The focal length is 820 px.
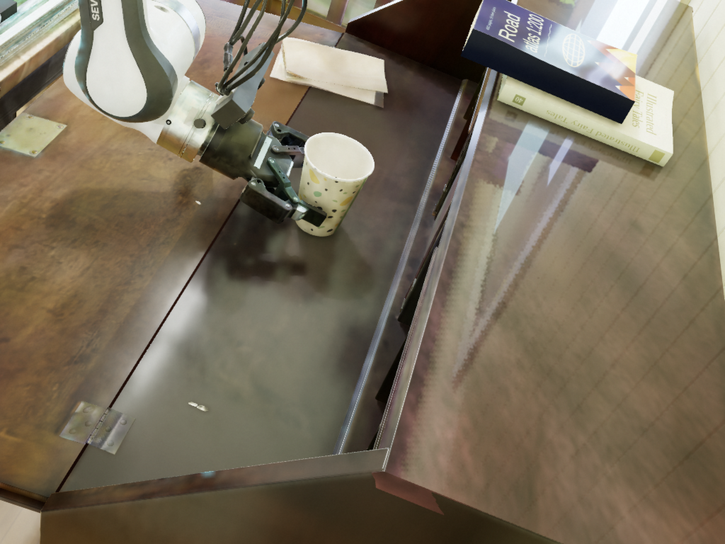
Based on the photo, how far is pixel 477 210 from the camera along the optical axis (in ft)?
2.491

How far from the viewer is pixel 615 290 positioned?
73.7cm

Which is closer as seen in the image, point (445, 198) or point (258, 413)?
point (258, 413)

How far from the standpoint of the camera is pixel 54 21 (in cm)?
130.0

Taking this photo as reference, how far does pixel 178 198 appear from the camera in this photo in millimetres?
1040

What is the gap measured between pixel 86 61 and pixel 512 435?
548 mm

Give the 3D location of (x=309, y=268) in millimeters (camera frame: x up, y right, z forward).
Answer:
(5, -65, 1009)

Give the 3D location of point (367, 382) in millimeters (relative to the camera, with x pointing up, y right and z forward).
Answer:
(-121, 5, 906)

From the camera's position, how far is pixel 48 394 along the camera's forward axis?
2.626 ft

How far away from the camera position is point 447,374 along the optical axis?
610mm

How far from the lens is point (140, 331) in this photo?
87.4 cm

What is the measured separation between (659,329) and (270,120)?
67.6 cm

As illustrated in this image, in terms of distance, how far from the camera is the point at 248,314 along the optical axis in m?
0.931

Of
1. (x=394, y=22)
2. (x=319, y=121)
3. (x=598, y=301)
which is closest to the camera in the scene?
(x=598, y=301)

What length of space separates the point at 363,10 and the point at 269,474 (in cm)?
158.8

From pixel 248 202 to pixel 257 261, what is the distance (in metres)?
0.073
